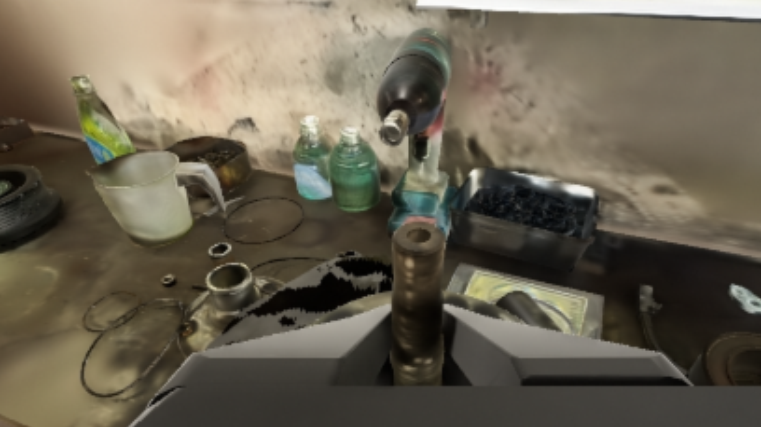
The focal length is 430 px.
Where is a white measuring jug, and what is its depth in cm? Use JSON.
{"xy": [166, 217], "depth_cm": 49.4}
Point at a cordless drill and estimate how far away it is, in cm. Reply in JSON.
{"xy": [411, 62], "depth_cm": 35.6}
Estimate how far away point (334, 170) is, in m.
0.534
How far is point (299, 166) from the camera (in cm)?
56.3
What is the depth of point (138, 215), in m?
0.476
